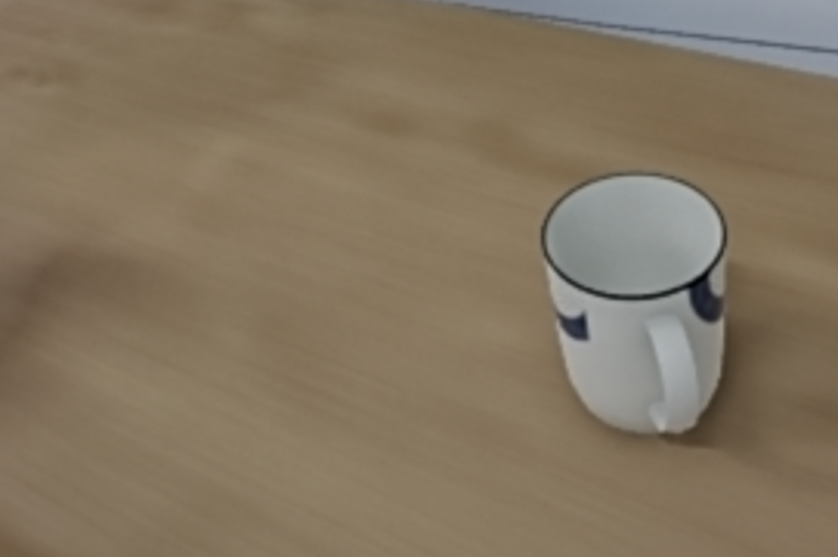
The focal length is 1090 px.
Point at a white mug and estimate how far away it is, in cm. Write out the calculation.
Pixel: (657, 270)
Edges: (633, 173), (633, 430)
Span in pixels = 430 - 173 = 257 px
Physical span ≈ 11.8 cm
Depth = focal length · physical span / span in pixels = 1090 · 11.8 / 257 = 50.0 cm
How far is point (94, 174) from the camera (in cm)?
76.0
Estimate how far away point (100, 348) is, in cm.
61.9
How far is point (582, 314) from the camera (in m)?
0.468
